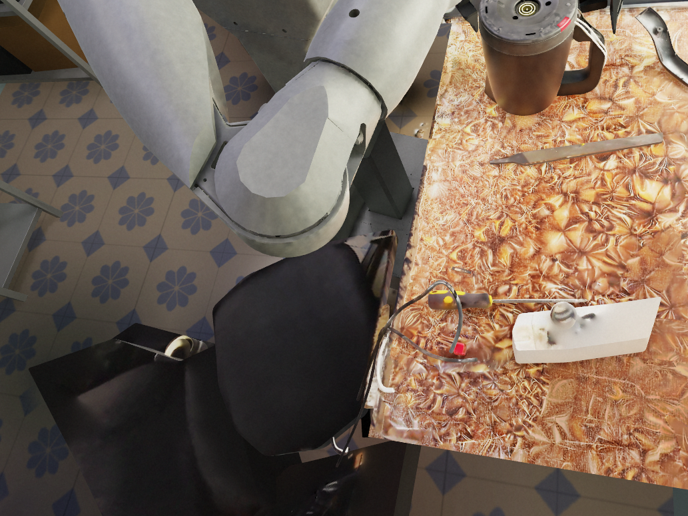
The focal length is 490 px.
How long is the white elongated block at (565, 341) physically?
20.0 cm
Hey, how wide's the white elongated block at (565, 341)?
8.0 cm
Can you estimate how far the white elongated block at (565, 341) is from the grey flat steel file at (615, 146)?
36.3 cm
